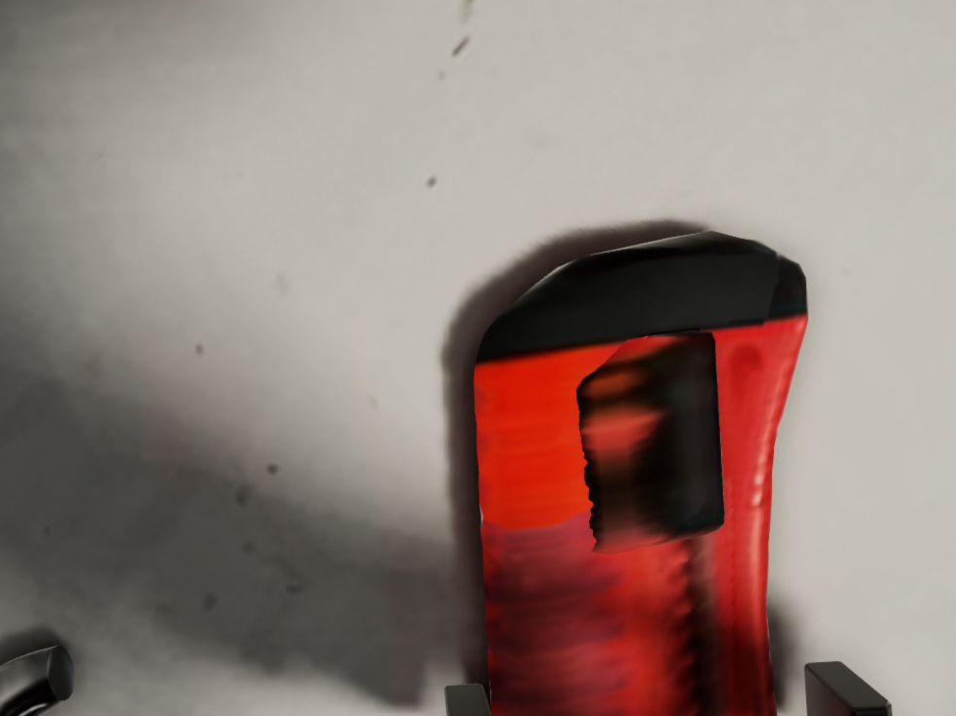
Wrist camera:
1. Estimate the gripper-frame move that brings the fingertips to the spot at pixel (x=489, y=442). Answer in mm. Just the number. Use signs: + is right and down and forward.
(-29, -52, 7)
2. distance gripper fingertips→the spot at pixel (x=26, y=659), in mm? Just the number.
126
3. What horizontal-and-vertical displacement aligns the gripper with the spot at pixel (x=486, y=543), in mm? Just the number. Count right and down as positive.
(-30, -32)
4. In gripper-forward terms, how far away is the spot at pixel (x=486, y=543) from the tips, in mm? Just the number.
9
